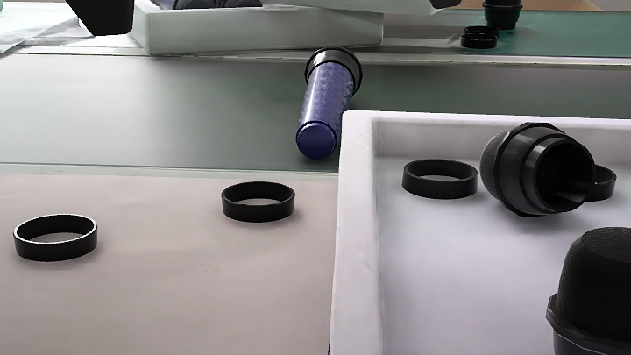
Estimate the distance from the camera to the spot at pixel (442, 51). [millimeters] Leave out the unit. 1097
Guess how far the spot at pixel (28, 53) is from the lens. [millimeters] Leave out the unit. 1064
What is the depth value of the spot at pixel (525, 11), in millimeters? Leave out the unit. 1371
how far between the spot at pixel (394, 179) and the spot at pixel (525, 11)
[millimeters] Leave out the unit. 871
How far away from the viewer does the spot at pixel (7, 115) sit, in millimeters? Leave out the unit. 822
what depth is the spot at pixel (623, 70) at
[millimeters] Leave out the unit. 1008
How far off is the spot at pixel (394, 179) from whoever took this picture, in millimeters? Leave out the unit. 572
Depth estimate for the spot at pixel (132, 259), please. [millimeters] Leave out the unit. 506
